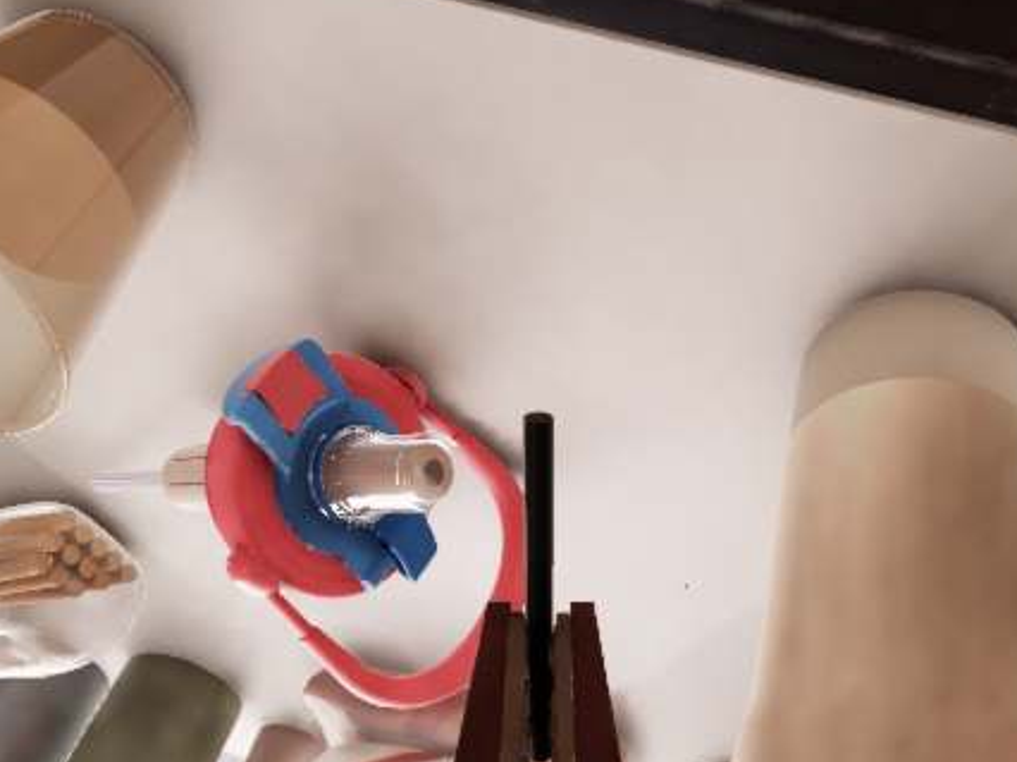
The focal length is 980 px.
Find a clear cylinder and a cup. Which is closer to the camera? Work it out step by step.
Clear cylinder: pixel (344, 483), depth ≈ 32.6 cm
Cup: pixel (32, 144), depth ≈ 24.8 cm
Compare the depths: 24.8 < 32.6
Answer: cup
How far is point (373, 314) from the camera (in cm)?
35.5
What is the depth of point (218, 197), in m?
0.332
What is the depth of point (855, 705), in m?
0.200
